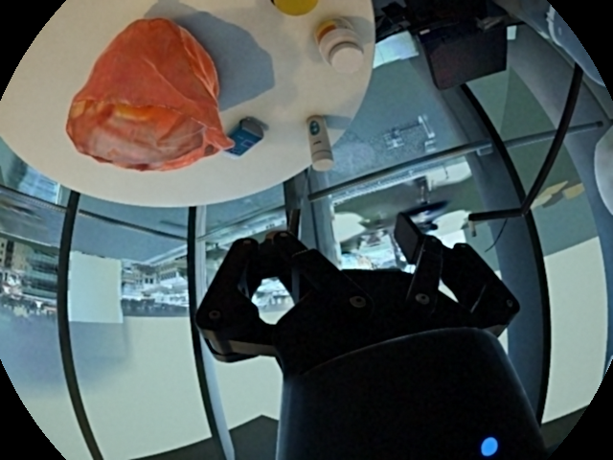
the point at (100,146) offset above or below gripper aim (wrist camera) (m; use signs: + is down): -0.072
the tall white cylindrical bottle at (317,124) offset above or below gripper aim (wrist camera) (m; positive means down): -0.049
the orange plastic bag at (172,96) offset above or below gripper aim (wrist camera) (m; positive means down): -0.107
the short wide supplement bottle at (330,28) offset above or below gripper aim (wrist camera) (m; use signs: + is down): -0.195
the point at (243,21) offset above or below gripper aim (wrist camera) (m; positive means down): -0.219
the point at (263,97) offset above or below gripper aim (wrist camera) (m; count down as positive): -0.105
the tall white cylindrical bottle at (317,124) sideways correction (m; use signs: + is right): -0.015
